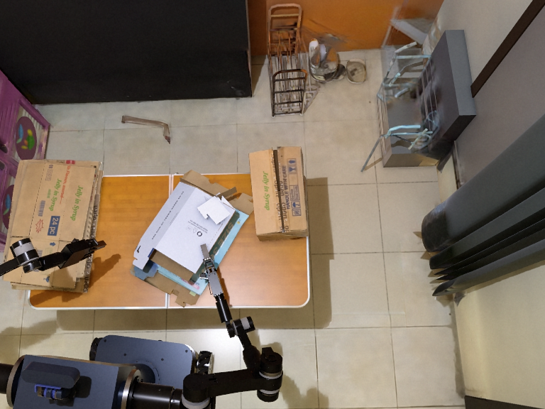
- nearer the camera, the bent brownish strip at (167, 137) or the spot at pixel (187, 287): The spot at pixel (187, 287)
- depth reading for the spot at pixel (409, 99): 307 centimetres
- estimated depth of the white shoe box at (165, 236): 221 centimetres
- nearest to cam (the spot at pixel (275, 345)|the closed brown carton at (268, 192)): The closed brown carton at (268, 192)
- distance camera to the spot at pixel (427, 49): 327 centimetres
